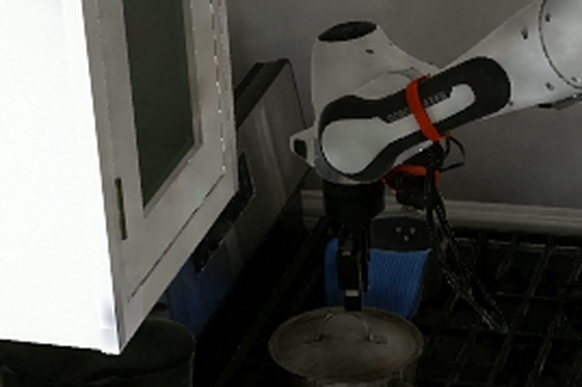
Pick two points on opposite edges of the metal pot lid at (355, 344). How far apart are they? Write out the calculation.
True size ~ 19.2 cm
Edge pixels: (268, 344), (421, 344)
Size in the image = 421 - 268 = 153 px
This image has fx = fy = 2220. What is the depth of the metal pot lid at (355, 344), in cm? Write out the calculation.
Depth = focal length * true size / size in the image = 2220 * 19.2 / 153 = 278.6 cm
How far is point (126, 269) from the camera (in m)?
2.128
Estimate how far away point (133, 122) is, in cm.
210.0
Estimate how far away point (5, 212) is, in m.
2.093
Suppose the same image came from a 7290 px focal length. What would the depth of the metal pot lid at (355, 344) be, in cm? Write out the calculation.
Depth = focal length * true size / size in the image = 7290 * 19.2 / 153 = 914.8 cm
